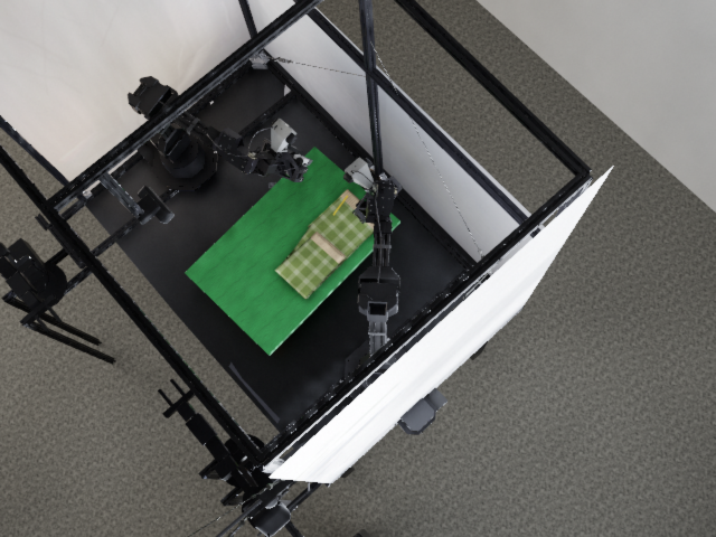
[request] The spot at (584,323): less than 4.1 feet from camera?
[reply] No
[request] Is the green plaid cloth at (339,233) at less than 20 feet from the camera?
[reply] Yes
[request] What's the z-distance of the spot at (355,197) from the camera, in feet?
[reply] 7.6 feet
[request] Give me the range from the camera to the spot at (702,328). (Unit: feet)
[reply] 9.7 feet
